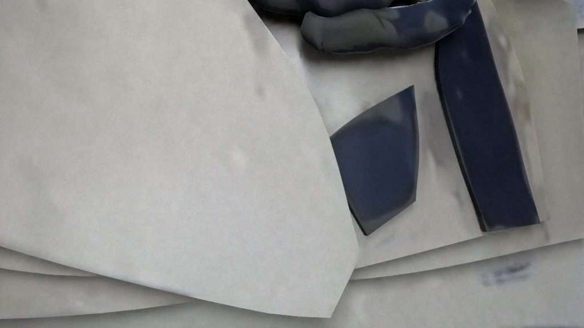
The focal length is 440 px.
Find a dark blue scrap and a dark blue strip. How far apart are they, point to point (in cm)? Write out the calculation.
Dark blue scrap: at (388, 149), depth ≈ 13.4 cm
Dark blue strip: at (472, 112), depth ≈ 14.9 cm
Offset across the image ≈ 3.4 cm
Depth offset = 14.9 − 13.4 = 1.5 cm
Total distance = √(offset across the image² + depth offset²) = √(3.4² + 1.5²) = 3.7 cm
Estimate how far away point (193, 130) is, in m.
0.106
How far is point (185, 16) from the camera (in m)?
0.107
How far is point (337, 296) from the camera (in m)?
0.118
